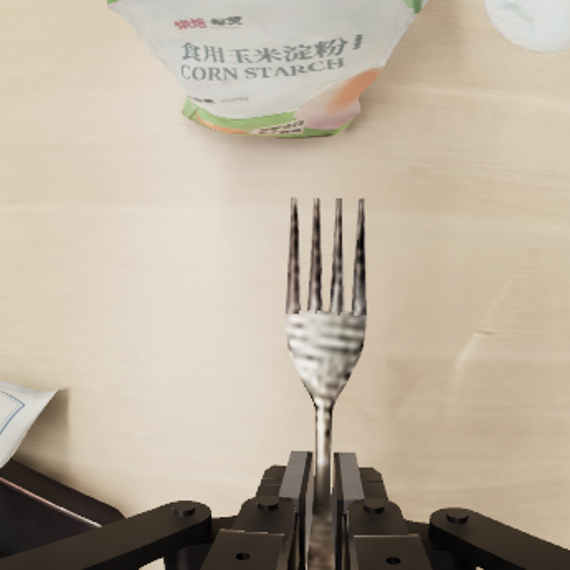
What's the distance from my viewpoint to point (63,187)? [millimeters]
From the viewpoint of this photo, point (63,187) is 342 mm away.

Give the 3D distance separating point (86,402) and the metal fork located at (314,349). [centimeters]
Measured in 3D, the distance from point (86,402) to the metal fork located at (314,349) is 25.7 cm.

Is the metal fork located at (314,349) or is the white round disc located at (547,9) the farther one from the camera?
Checking the metal fork located at (314,349) against the white round disc located at (547,9), the farther from the camera turns out to be the white round disc.

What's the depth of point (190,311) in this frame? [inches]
Point (190,311) appears at a camera distance of 13.2 in.

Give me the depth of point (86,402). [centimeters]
From where the picture was taken, point (86,402) is about 34.4 cm away.

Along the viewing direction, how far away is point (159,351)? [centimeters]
The distance between the lens and point (159,351) is 33.7 cm.

